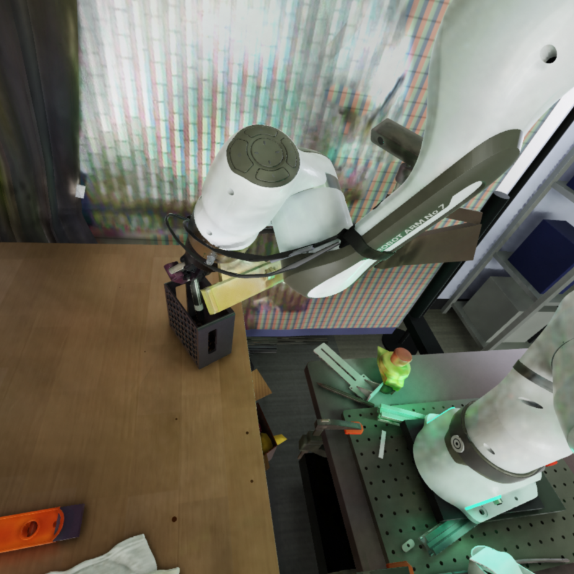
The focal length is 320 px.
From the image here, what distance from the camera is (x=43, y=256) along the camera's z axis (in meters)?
0.788

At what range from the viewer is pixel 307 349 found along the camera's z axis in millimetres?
1805

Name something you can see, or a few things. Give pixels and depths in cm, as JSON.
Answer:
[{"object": "orange spirit level", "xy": [5, 537], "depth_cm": 38.8}, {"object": "white bracket", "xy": [359, 388], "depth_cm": 71.9}]

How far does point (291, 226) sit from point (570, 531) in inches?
29.64

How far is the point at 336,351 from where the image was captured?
6.022 feet

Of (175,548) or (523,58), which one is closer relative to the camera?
(523,58)

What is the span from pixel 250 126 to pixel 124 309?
0.563m

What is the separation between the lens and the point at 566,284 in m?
1.526

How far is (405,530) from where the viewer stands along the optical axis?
0.525 m

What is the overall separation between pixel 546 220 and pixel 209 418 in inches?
74.24

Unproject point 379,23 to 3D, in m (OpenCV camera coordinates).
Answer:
(0.222, -0.641, 0.859)

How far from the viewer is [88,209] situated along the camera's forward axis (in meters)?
1.033

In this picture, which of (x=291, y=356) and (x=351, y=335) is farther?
(x=351, y=335)

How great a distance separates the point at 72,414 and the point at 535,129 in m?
1.531

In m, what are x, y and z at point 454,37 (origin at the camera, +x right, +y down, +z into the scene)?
(0.119, -0.178, 0.253)

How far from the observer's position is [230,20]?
79.0cm

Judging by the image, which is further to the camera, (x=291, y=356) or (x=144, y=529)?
(x=291, y=356)

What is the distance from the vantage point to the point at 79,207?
1.002 m
